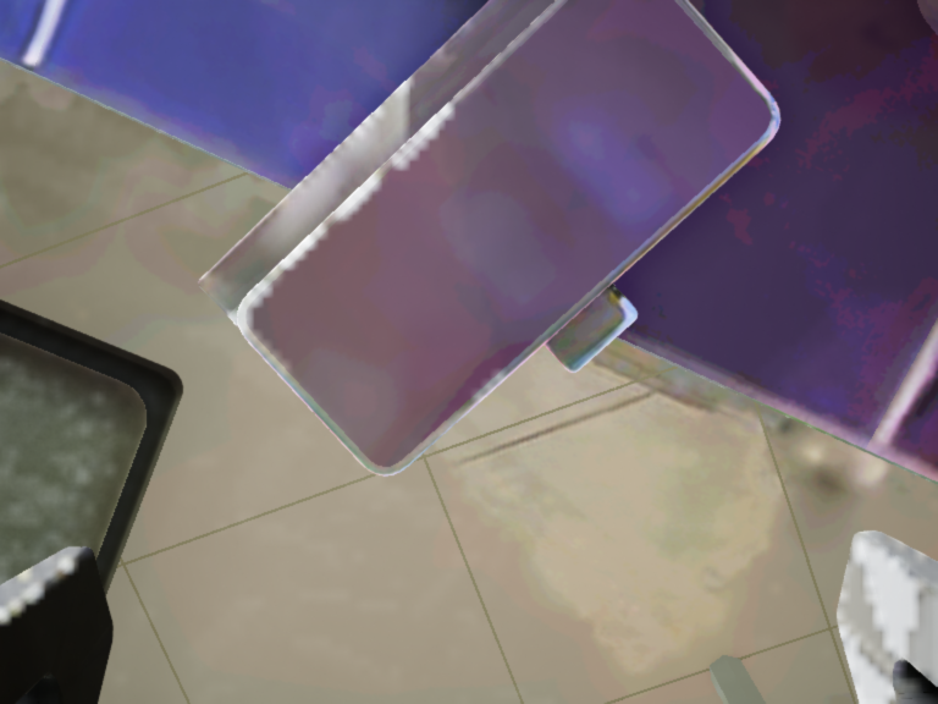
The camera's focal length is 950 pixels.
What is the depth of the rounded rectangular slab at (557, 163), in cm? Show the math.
Real size ≈ 16.5 cm
Opposite edges: (307, 405), (706, 20)
Size in pixels = sqrt((706 - 307)^2 + (405 - 20)^2) = 554 px
Depth = focal length * real size / size in pixels = 950 * 16.5 / 554 = 28.3 cm
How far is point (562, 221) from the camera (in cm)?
28.3
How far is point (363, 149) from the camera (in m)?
0.294
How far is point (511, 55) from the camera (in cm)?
27.8
